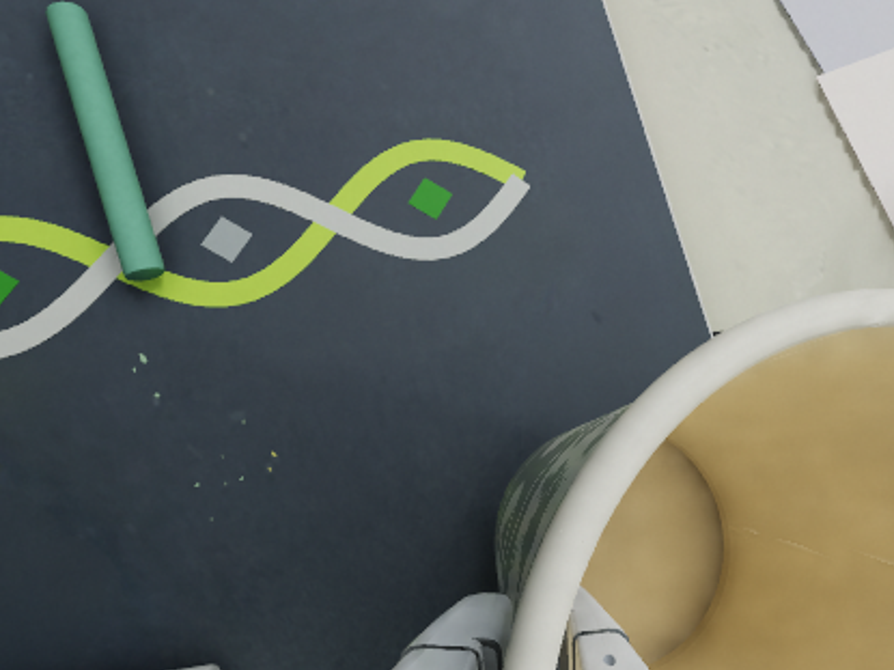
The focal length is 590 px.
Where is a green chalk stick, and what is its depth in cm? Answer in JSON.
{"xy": [128, 207], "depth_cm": 15.8}
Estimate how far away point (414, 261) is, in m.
0.179
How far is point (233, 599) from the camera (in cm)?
15.4
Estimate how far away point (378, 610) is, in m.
0.160
